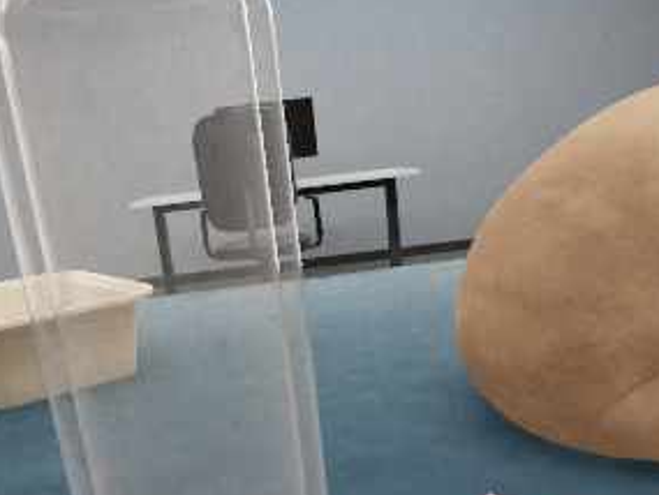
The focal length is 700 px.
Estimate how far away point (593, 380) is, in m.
0.24
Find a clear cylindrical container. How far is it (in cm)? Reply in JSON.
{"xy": [179, 352], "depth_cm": 14.2}
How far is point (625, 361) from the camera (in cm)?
23.2
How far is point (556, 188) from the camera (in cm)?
26.4
